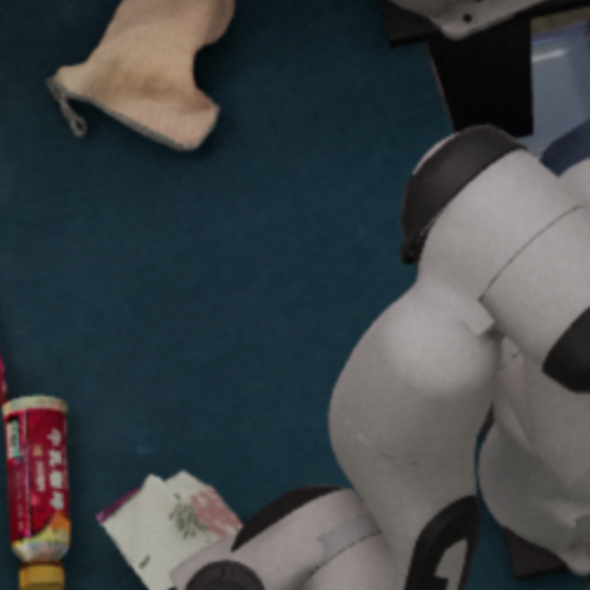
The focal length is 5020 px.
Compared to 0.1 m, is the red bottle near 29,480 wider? no
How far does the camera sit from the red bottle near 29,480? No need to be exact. 4.3 m
